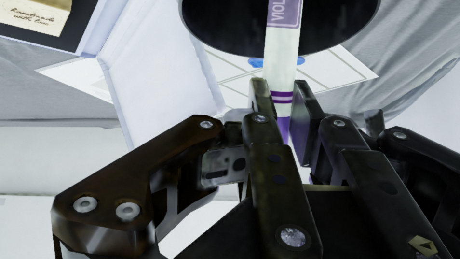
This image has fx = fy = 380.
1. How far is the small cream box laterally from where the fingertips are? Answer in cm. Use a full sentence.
Seen from the wrist camera, the small cream box is offset from the fingertips by 17.6 centimetres to the left.
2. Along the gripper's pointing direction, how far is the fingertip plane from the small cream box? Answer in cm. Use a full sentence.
For the fingertips to be even with the small cream box, the arm must advance 13.7 centimetres.
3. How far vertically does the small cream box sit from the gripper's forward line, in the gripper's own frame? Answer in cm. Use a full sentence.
In the gripper's frame, the small cream box sits relative to its pointing line, up or down, at 1.1 centimetres up.
